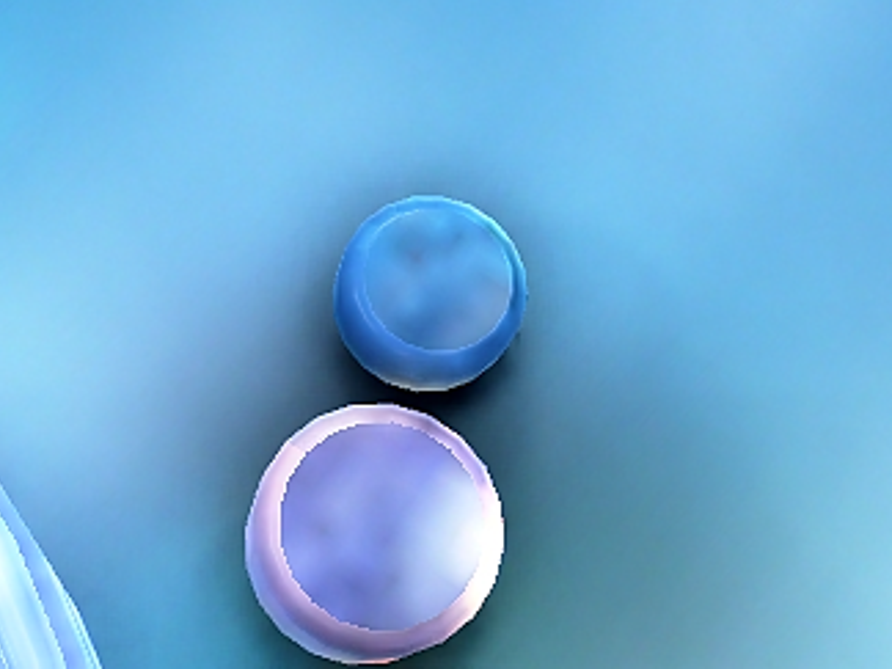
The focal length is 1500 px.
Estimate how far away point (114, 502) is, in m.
0.202
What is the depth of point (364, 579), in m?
0.179
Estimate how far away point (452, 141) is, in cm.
22.3
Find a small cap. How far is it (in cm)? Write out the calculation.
Position in the image: (328, 554)
Edge pixels: (245, 534), (503, 534)
Apparent span = 503 - 245 = 258 px
Real span: about 3.2 cm
Distance = focal length * real span / apparent span = 1500 * 3.2 / 258 = 18.6 cm
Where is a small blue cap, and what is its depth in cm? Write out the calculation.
Position in the image: (452, 298)
Edge pixels: (374, 374), (481, 214)
Apparent span = sqrt((481 - 374)^2 + (374 - 214)^2) = 192 px
Real span: about 2.6 cm
Distance = focal length * real span / apparent span = 1500 * 2.6 / 192 = 20.3 cm
